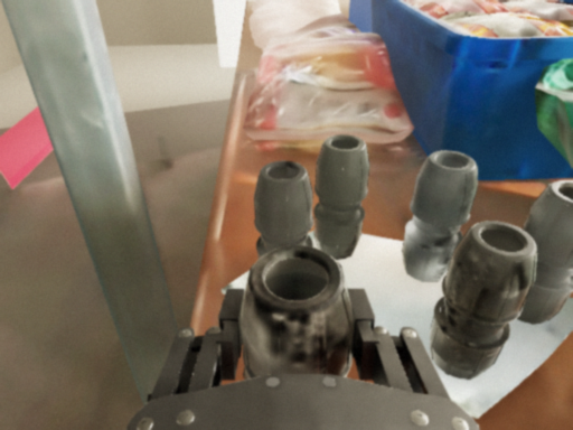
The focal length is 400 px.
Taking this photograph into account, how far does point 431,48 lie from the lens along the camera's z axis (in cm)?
50.1

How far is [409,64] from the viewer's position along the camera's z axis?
60.4cm

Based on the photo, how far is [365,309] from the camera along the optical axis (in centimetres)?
15.2

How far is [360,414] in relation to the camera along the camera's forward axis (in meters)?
0.10

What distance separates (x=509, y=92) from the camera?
429 mm

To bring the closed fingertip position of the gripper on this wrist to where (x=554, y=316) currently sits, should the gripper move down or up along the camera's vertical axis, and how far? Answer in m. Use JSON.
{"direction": "down", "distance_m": 0.039}

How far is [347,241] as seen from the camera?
359mm

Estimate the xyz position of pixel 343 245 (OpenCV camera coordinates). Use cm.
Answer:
(5.1, 2.8, 36.1)

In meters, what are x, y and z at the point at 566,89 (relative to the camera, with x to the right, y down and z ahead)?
(0.280, -0.126, 0.399)

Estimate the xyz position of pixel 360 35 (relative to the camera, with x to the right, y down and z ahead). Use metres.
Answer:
(0.110, -0.267, 0.593)

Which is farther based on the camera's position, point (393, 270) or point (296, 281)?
point (393, 270)

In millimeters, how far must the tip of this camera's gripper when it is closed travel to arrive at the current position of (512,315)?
144

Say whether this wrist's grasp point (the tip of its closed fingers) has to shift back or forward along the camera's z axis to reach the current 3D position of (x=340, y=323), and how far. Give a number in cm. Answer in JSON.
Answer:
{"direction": "back", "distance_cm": 2.5}

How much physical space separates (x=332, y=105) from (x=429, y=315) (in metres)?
0.30

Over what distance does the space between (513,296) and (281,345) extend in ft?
0.49

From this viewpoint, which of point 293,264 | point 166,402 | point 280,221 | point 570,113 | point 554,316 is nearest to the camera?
point 166,402

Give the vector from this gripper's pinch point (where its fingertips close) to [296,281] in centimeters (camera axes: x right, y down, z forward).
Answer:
(0.0, -1.1, 0.9)

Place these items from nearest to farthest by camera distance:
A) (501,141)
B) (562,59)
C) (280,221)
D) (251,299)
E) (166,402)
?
(166,402) → (251,299) → (280,221) → (562,59) → (501,141)

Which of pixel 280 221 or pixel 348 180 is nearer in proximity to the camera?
pixel 280 221

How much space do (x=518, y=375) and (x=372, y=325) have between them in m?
0.19

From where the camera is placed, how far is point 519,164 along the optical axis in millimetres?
490

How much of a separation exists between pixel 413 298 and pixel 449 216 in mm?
77

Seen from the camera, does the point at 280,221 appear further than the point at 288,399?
Yes

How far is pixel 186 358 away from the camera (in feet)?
0.43

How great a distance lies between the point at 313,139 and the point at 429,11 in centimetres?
25.4

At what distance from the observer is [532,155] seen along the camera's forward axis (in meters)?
0.48

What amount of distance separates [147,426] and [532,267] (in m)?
0.21
